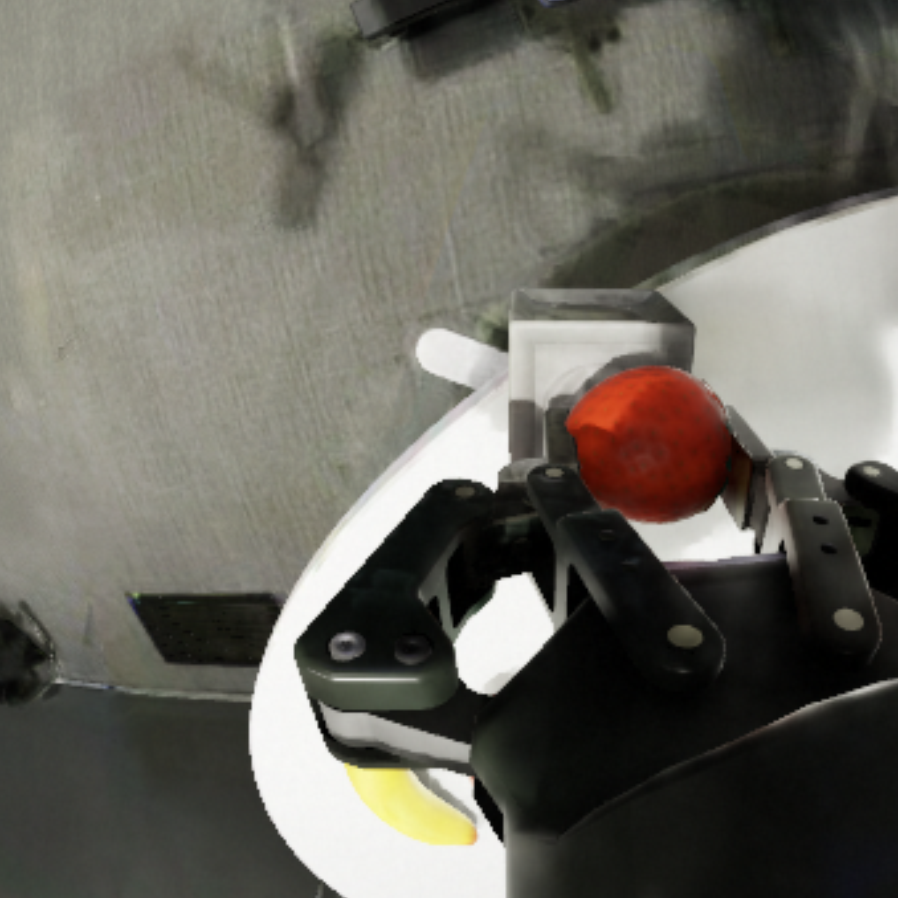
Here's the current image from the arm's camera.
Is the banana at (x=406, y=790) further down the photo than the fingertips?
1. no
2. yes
2.
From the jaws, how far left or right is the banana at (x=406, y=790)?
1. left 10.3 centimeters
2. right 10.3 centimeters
1.
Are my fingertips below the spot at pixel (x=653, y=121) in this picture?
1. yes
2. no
1.
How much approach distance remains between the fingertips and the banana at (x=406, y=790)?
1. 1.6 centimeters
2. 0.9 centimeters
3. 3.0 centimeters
3.
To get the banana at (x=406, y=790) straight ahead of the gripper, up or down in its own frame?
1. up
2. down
2.
